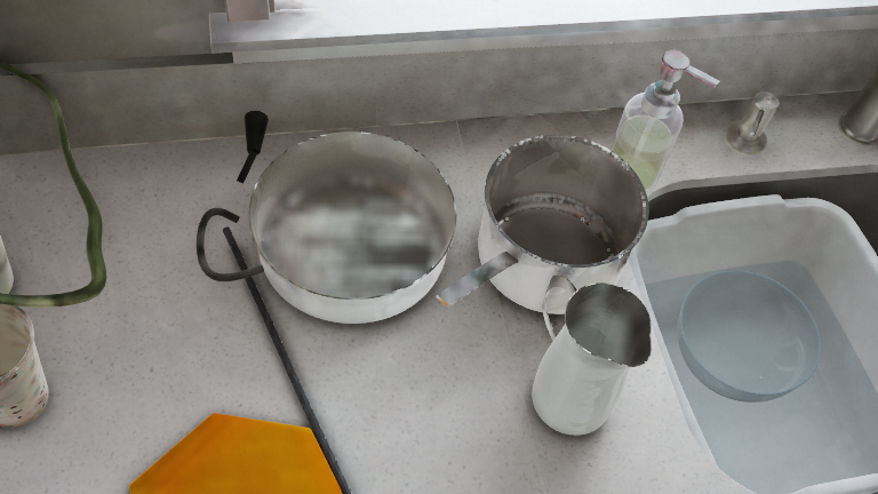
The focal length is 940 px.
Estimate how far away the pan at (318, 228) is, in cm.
100.4
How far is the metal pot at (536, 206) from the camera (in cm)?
101.4
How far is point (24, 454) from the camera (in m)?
0.882
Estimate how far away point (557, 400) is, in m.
0.892
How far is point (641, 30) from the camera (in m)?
1.094
